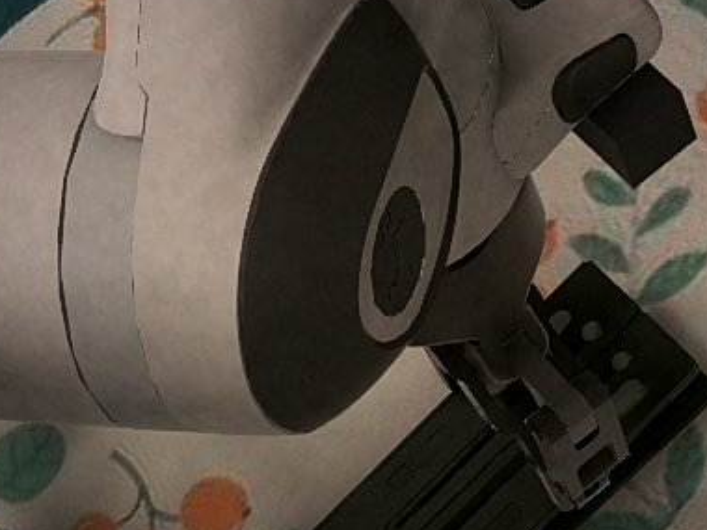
1. Quick one: depth of pixel [108, 2] (cm)?
64.4 cm.
2. what is distance of pixel [447, 305] to the camera
I need it in cm.
79.2 cm.
3. Which would the camera see as farther away: pixel [54, 482] or pixel [125, 25]?
Pixel [54, 482].
4. Say whether pixel [86, 447] is located less than 50 cm from the camera that shot this. True or false?
False.
5. distance camera pixel [84, 387]
I need it in cm.
65.1 cm.
